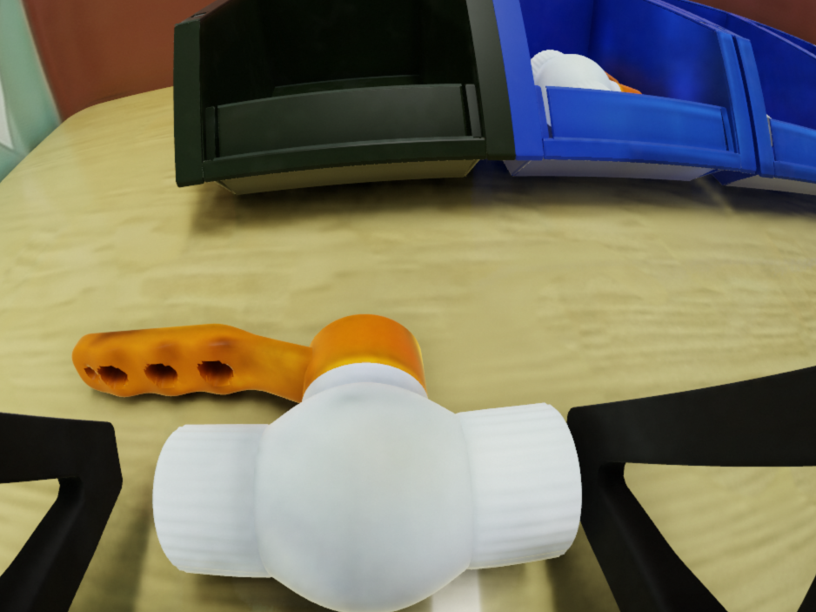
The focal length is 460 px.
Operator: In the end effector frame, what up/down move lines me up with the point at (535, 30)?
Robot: Up 19.3 cm
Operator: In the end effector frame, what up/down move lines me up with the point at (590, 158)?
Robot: Up 7.5 cm
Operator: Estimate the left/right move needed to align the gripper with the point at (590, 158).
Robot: Right 9.0 cm
